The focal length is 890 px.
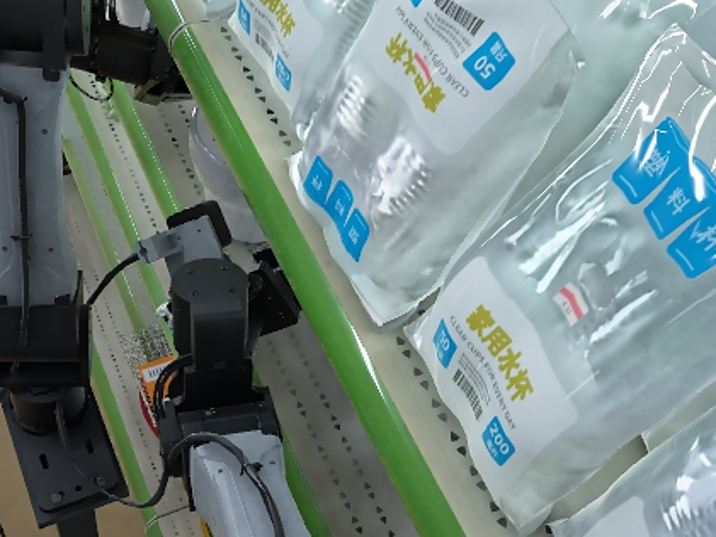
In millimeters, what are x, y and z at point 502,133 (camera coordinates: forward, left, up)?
(502, -81, 76)

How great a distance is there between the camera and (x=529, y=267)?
0.486 meters

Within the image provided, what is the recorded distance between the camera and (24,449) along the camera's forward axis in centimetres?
79.5

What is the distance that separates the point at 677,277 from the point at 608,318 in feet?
0.133

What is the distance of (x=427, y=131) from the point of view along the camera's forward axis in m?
0.529

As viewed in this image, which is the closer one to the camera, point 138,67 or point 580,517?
point 580,517

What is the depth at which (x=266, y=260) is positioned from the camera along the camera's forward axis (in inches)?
30.58

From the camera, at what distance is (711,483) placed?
1.346 ft

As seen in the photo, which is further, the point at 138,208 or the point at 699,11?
the point at 138,208

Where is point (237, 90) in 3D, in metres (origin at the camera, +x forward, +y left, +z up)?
(0.719, 0.097, 0.143)

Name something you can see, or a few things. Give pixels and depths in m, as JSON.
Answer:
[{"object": "clear plastic bag", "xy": [548, 354], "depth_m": 0.472}]

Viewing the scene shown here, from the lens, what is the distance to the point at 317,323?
0.624 m

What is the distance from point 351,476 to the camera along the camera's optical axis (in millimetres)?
844

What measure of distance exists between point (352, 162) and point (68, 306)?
28.2 centimetres

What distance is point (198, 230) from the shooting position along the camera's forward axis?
73.8 centimetres

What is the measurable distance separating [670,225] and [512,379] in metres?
0.117

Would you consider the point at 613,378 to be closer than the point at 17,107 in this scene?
Yes

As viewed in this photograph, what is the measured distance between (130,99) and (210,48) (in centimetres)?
37.1
